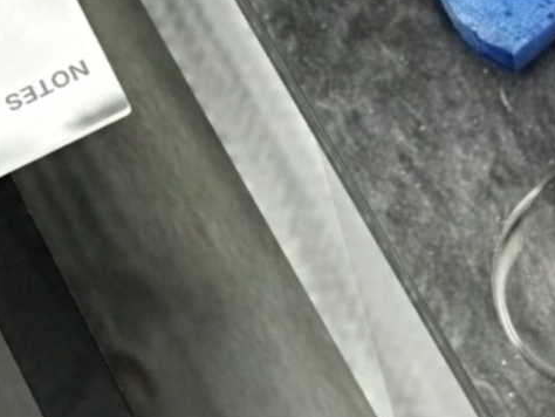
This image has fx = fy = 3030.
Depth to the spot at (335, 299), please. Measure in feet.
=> 6.8
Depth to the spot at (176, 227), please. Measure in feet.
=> 8.1
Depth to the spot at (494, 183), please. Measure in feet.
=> 5.0
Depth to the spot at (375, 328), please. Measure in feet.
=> 6.2
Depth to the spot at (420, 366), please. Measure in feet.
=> 5.7
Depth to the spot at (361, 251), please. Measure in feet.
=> 5.7
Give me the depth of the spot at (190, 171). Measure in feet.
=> 8.2
